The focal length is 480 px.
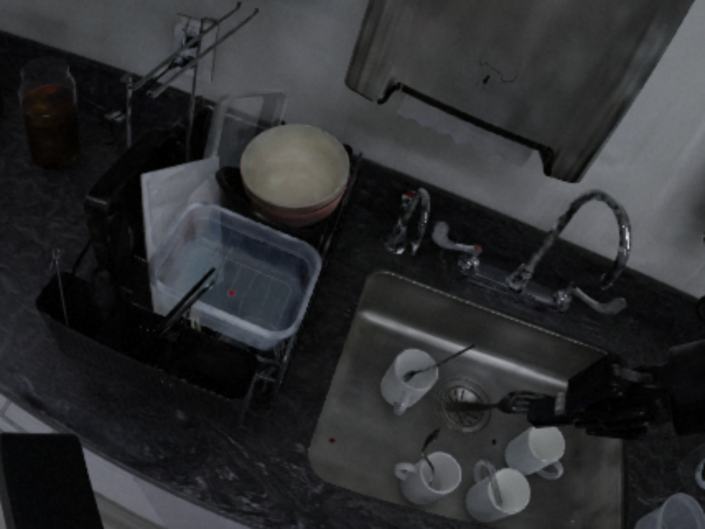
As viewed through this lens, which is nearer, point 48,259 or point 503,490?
point 48,259

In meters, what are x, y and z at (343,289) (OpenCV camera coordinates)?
(-0.015, 0.040, 0.780)

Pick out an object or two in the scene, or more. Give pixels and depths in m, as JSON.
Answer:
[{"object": "white mug", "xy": [513, 480], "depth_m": 0.714}, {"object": "bowl", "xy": [318, 160], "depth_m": 0.711}, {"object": "fork", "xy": [511, 402], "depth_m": 0.416}]

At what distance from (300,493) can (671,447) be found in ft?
2.22

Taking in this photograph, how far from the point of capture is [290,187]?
0.70 metres

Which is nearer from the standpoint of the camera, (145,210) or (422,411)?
(145,210)

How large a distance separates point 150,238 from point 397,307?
1.671 ft

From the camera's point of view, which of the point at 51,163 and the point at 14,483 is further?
the point at 51,163

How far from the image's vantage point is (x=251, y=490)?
54.3cm

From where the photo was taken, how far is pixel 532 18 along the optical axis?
1.355 feet

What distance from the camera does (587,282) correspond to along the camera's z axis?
898 mm

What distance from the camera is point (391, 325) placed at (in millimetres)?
927

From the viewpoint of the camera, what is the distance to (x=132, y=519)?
1147 mm

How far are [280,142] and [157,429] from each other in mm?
439

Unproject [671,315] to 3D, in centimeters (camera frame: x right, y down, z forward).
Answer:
(70.0, 12.9, 89.8)

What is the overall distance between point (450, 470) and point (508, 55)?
23.72 inches

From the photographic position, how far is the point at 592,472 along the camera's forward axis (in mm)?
766

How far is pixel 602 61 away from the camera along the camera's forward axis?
1.403 feet
